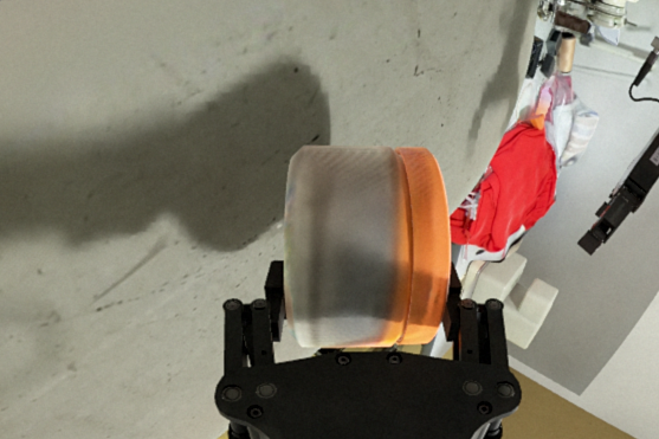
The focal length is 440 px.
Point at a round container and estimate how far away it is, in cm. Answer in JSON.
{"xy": [328, 277], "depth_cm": 15.2}
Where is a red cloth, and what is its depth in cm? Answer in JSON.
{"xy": [506, 202], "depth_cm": 92.6}
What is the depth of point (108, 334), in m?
0.19
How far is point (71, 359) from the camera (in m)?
0.18
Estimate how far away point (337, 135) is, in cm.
27.3
